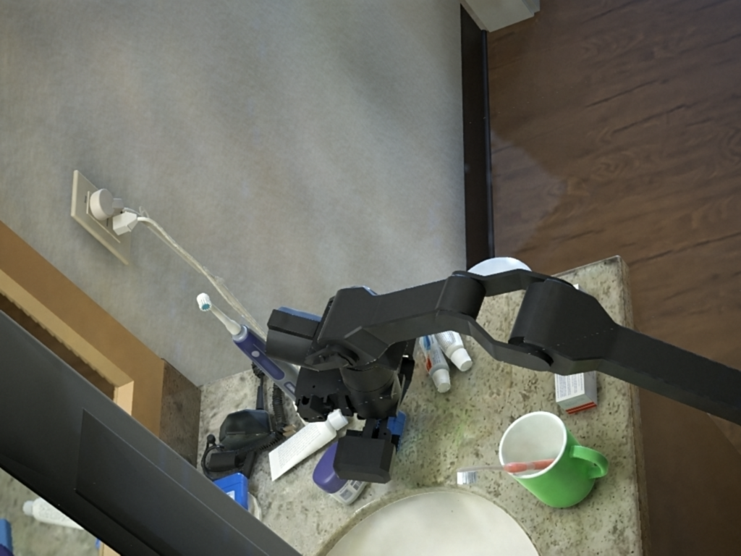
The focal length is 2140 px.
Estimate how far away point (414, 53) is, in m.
3.599
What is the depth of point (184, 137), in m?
2.779
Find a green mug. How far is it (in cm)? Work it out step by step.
Location: (553, 484)
Opposite edges: (510, 425), (589, 492)
Apparent span = √((589 - 510)² + (492 - 425)²) = 104 px
Real span ≈ 10.7 cm
Distance = focal length · real span / apparent span = 2140 · 10.7 / 104 = 220.2 cm
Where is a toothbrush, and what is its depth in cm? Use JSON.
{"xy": [467, 472], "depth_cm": 212.1}
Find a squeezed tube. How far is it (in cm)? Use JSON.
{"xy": [434, 352], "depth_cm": 240.6}
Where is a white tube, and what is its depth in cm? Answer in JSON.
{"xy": [294, 449], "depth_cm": 244.2}
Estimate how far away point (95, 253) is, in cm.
249.9
